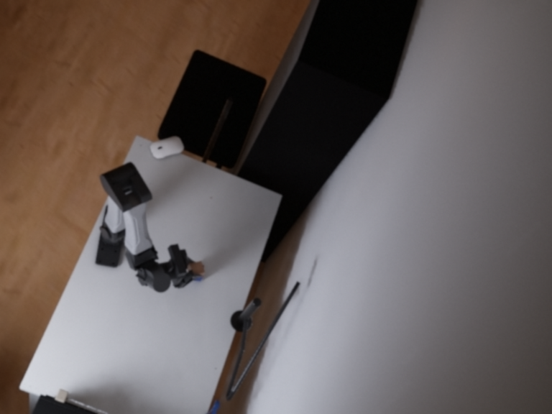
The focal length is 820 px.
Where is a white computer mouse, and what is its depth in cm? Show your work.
Pixel: (159, 149)
Edge pixels: (152, 151), (181, 143)
Apparent span = sqrt((181 - 152)**2 + (151 - 143)**2) = 30 px
Real span ~ 10.2 cm
Depth = focal length * real span / apparent span = 820 * 10.2 / 30 = 278.8 cm
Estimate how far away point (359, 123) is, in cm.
237.8
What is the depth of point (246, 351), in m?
2.974
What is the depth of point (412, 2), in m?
2.408
